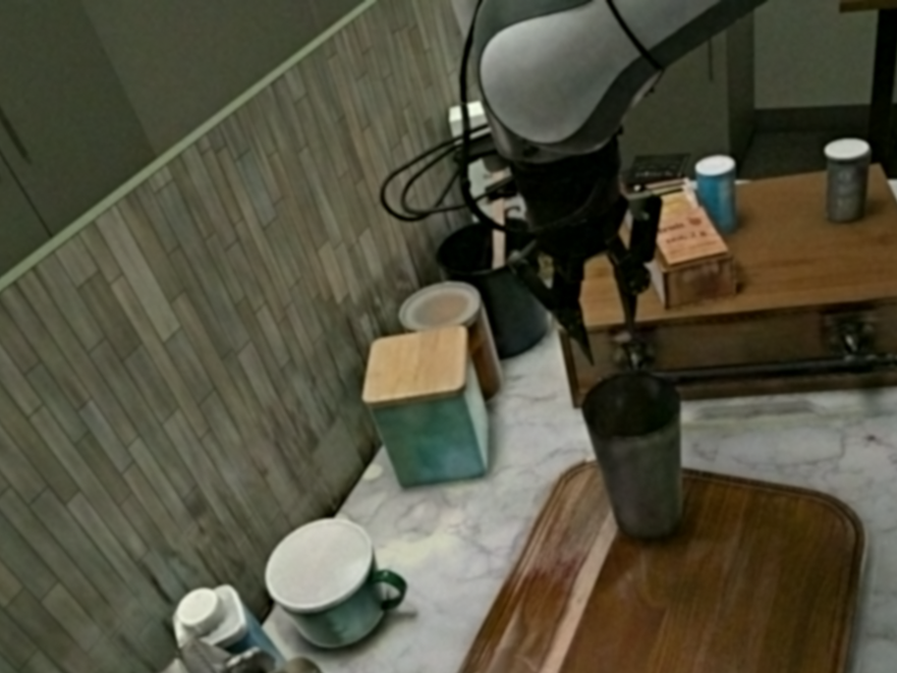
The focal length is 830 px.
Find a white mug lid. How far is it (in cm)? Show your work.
Position in the image: (338, 546)
Edge pixels: (268, 591), (370, 540)
Span in the image = sqrt((370 - 268)^2 + (591 - 540)^2) = 114 px
True span: about 11.2 cm
Distance = focal length * true span / span in the image = 830 * 11.2 / 114 = 81.5 cm
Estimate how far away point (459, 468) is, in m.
0.985
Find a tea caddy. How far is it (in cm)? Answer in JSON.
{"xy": [686, 287], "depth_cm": 92.2}
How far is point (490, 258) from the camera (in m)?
1.211
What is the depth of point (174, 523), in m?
0.786
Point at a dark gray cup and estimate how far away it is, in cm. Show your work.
Position in the image: (625, 418)
Edge pixels: (630, 372), (632, 538)
Span in the image = sqrt((632 - 630)^2 + (538 - 372)^2) = 166 px
True span: about 17.1 cm
Distance = focal length * true span / span in the image = 830 * 17.1 / 166 = 85.5 cm
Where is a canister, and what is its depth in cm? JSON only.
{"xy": [412, 436], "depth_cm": 95.7}
